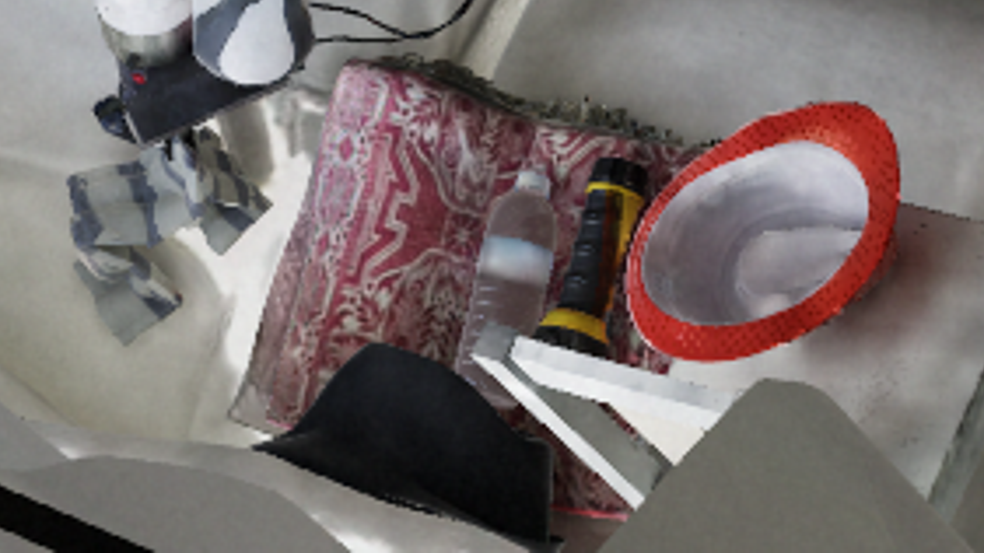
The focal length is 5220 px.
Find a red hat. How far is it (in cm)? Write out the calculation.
Location: (695, 278)
Edges: (634, 325), (895, 151)
Apparent size = √((895 - 634)² + (325 - 151)²) = 314 px
Real size ≈ 25.4 cm
Distance = focal length × real size / apparent size = 5220 × 25.4 / 314 = 422.3 cm
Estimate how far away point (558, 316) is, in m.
4.32
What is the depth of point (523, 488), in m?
4.24
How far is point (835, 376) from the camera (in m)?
4.03
